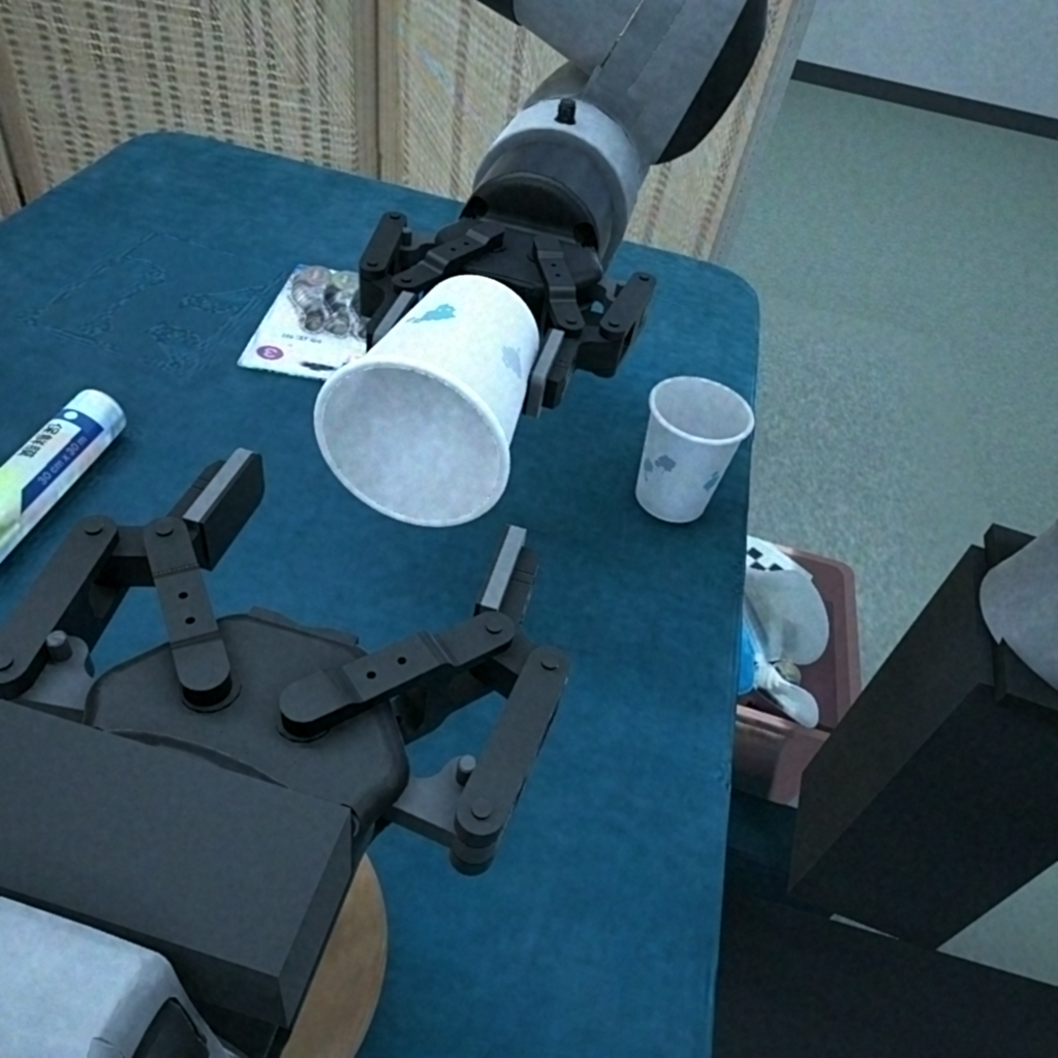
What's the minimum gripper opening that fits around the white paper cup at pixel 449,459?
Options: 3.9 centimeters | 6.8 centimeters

6.8 centimeters

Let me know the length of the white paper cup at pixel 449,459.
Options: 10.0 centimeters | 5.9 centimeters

10.0 centimeters

